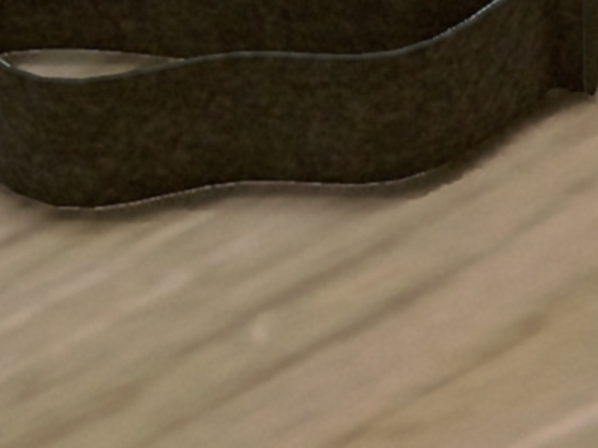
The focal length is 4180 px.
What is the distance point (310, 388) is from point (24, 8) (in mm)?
84

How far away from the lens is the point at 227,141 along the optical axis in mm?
530

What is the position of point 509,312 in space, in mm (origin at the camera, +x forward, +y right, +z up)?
(511, 26, -11)

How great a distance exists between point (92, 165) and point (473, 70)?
50 mm

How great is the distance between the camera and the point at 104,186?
1.736ft

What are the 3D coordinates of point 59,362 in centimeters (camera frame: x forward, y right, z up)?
(50.6, -2.9, -1.7)

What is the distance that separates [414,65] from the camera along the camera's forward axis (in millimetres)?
524

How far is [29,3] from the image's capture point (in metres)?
0.557

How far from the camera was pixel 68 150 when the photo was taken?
1.725 feet

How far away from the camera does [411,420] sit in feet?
1.622

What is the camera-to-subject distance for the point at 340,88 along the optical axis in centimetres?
52.4

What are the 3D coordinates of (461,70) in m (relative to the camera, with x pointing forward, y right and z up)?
(0.530, 0.021, 0.020)

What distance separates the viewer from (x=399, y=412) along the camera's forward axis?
496 millimetres

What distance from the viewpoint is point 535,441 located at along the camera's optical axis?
0.490 m

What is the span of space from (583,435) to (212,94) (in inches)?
2.75

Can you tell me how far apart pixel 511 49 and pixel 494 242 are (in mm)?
28

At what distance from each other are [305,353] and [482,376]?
2.2 cm
